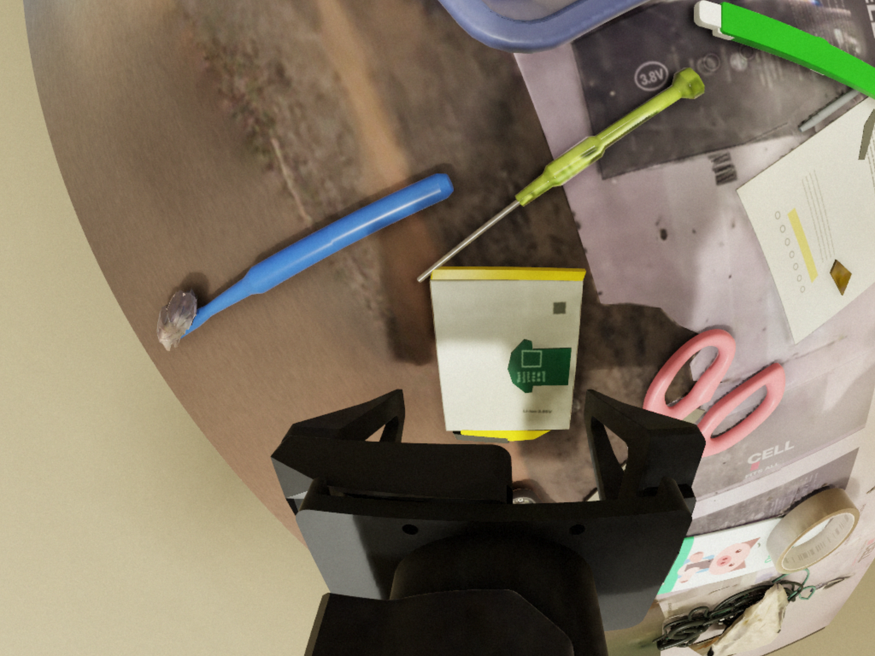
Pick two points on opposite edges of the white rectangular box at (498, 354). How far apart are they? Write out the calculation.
True span ≈ 7.0 cm
Edge pixels: (436, 354), (576, 354)
Span in the image = 576 - 436 = 140 px
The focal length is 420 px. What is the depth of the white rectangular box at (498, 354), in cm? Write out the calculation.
Distance from the camera = focal length · true span / span in the image = 420 · 7.0 / 140 = 21.0 cm
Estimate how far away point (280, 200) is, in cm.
17.8
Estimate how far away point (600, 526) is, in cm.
9.2
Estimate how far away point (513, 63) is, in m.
0.151
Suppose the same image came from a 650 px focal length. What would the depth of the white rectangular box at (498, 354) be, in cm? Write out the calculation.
Distance from the camera = focal length · true span / span in the image = 650 · 7.0 / 140 = 32.5 cm
